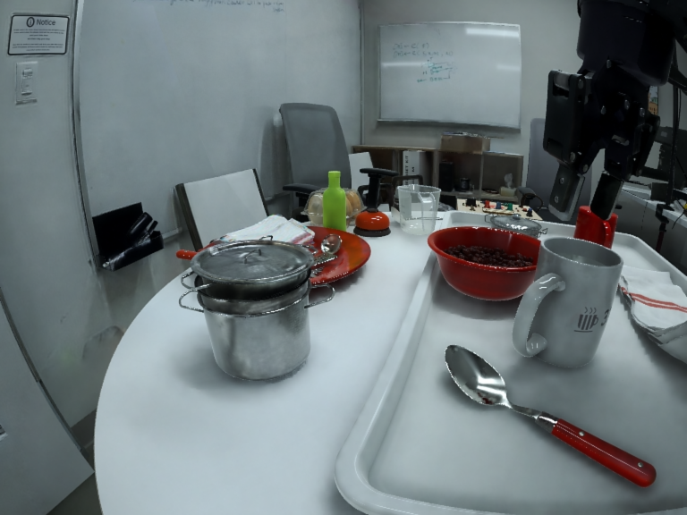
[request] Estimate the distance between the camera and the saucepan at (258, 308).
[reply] 9.1in
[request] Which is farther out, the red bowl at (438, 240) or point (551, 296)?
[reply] the red bowl at (438, 240)
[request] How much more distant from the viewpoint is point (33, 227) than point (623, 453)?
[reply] 21.0in
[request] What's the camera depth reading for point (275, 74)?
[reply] 63.2in
